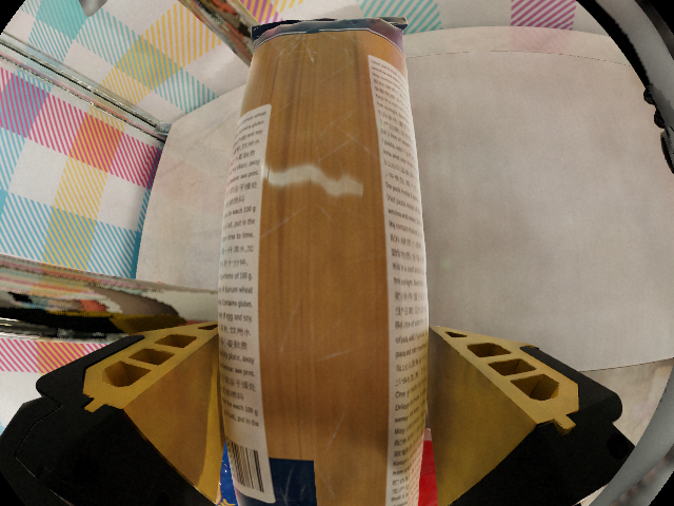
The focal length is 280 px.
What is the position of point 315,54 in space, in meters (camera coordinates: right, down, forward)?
(-0.008, -0.074, 0.085)

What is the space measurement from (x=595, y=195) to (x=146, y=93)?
56.9 cm

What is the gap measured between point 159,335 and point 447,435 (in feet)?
0.291

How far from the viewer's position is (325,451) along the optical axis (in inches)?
2.44

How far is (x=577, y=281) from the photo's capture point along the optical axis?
0.097 m

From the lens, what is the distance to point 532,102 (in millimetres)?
118

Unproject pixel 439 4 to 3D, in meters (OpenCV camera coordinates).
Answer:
(0.113, -0.273, 0.203)

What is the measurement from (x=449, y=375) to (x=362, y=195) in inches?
2.21

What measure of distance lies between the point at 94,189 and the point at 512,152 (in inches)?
21.66

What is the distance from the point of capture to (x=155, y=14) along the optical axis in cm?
19.5

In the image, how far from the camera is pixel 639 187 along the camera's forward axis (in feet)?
0.275

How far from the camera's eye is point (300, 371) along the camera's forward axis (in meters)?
0.066

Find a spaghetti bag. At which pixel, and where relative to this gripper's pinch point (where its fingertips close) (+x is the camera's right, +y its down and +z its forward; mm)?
(309, 404), offset (-5, 9, -31)

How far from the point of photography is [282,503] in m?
0.059

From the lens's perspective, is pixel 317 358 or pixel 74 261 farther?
pixel 74 261

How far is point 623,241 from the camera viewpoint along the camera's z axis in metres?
0.087

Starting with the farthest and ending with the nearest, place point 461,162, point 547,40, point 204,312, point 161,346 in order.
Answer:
point 547,40, point 461,162, point 204,312, point 161,346

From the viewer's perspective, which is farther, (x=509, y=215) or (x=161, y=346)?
(x=509, y=215)
